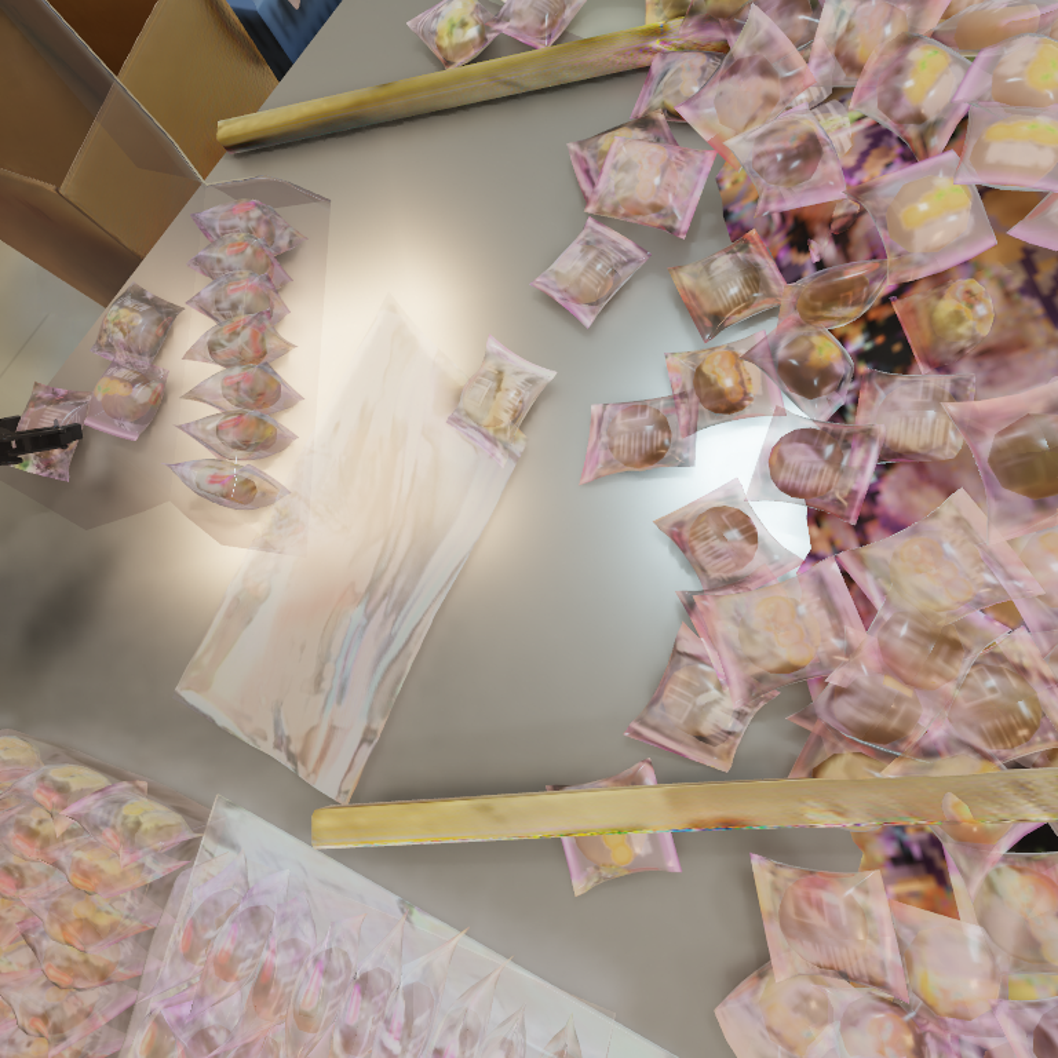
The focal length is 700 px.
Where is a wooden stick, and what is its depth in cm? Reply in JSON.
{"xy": [617, 48], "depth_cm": 64.8}
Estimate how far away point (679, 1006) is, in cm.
49.0
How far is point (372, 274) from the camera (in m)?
0.69
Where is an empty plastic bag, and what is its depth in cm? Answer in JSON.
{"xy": [387, 520], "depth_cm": 60.7}
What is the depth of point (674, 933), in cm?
50.1
